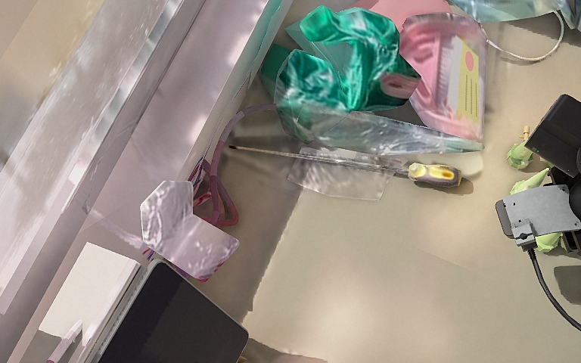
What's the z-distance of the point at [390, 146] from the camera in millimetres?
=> 1017
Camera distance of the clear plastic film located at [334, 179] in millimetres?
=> 1032
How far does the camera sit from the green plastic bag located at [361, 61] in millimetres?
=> 960
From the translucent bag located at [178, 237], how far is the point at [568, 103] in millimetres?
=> 415
